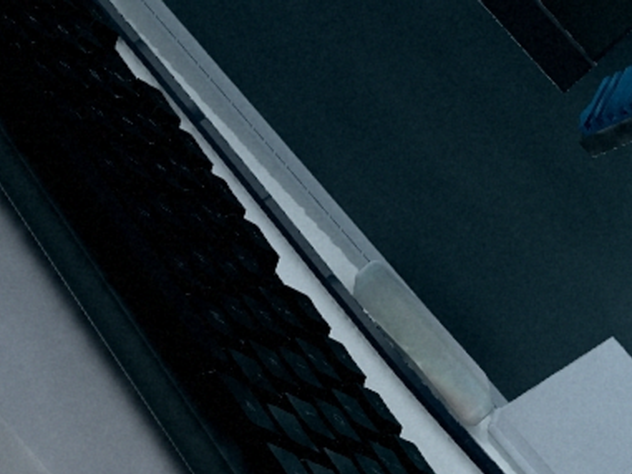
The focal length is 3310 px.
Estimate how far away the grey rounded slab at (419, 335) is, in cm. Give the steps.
Physical span ≈ 6.8 cm
Edges: (361, 270), (489, 413)
Span in pixels = √((489 - 361)² + (413 - 270)²) = 192 px
Distance from the camera = focal length × physical span / span in pixels = 3310 × 6.8 / 192 = 117.2 cm
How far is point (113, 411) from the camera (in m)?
0.76
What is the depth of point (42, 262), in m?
0.81
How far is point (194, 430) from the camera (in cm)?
76.9
